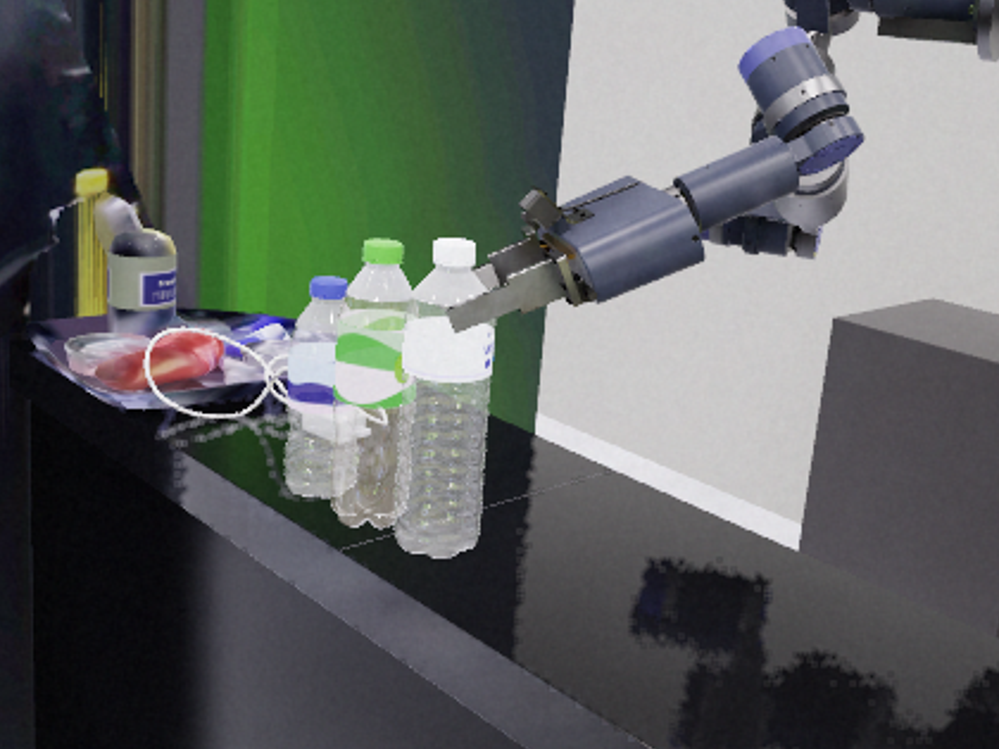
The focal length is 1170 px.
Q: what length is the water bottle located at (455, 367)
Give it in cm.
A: That's around 21.7 cm.
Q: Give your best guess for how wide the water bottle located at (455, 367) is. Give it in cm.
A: The water bottle located at (455, 367): about 6.4 cm.
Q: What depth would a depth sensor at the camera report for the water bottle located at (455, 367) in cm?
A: The water bottle located at (455, 367) sits about 83.5 cm away.
